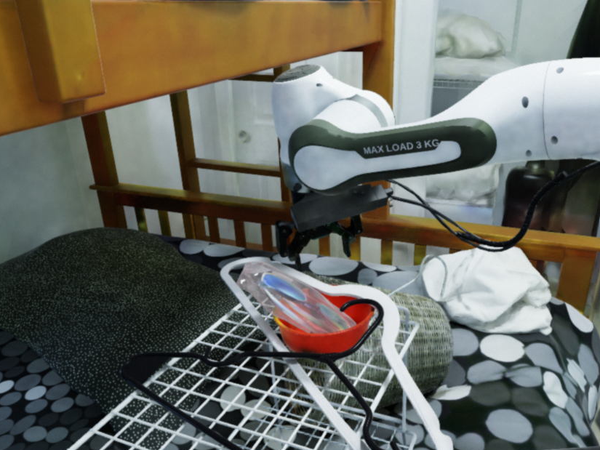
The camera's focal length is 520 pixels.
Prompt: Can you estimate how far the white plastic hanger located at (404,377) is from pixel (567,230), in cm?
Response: Around 226.8 cm, point to point.

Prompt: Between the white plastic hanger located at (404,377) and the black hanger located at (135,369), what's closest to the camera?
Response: The white plastic hanger is closer.

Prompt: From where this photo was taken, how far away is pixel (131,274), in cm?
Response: The camera is 121.7 cm from pixel (131,274).

